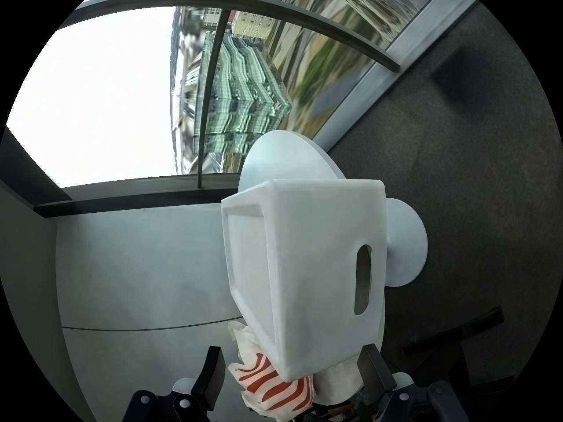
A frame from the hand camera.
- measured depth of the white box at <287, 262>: 19 cm.
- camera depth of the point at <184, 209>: 155 cm.
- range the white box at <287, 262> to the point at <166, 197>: 168 cm.
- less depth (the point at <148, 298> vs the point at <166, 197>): The point at <148, 298>.
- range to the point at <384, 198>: 24 cm.
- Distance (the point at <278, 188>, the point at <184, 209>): 159 cm.
